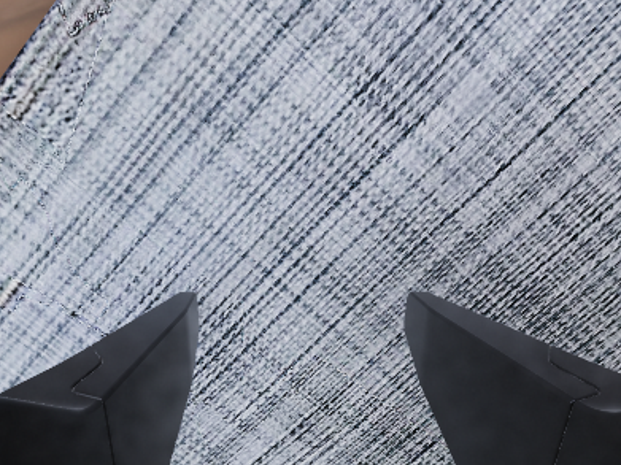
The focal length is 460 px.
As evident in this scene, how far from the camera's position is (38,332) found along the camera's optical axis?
0.141 m

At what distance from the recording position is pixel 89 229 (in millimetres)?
135

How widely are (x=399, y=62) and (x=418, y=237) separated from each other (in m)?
0.052

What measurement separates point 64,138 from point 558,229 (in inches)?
5.99

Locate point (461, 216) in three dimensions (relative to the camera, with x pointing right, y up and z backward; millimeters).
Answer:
(44, 4, -149)

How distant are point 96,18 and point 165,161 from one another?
4.2 centimetres

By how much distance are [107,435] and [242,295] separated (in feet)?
0.300

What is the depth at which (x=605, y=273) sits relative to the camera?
159 mm

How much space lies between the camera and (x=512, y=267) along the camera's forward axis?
0.510ft

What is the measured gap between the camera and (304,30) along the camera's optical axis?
130 mm

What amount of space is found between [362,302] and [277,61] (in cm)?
7.9

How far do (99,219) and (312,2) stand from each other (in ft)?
0.287

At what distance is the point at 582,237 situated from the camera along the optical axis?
0.510 feet

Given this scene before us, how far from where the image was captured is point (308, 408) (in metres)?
0.160

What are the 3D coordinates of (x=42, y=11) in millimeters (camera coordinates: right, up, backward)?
(-76, 61, -122)

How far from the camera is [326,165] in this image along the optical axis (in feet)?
0.458

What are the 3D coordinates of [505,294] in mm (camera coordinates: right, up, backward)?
(61, -20, -157)

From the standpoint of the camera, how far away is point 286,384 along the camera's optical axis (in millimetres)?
157
